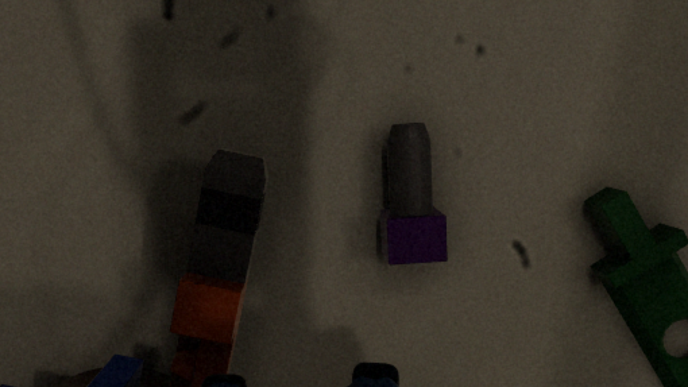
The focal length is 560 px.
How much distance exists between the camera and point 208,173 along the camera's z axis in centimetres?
16.1

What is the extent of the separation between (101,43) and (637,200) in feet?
0.665

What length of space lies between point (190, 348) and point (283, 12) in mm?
119

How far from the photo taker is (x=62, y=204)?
0.201m

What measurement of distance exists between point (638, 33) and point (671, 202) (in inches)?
2.49

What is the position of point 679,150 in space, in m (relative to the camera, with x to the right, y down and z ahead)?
(0.122, -0.016, 0.210)

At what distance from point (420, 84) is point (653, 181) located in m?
0.094

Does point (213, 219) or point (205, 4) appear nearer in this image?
point (213, 219)

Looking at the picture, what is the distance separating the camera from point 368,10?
198mm

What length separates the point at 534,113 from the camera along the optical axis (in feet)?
0.674

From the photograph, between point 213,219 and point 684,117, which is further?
point 684,117

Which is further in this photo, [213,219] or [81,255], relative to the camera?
[81,255]

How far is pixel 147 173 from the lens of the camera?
20.1 centimetres

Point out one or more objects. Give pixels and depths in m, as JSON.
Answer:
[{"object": "green bar", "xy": [658, 289], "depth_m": 0.210}, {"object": "bushing", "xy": [408, 184], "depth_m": 0.188}, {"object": "rack", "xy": [232, 192], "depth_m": 0.162}]

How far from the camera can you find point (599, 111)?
207 millimetres

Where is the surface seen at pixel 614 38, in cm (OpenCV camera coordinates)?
(9.5, -5.5, 20.4)

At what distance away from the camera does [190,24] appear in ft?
0.640

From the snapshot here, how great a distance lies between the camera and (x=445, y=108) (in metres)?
0.204
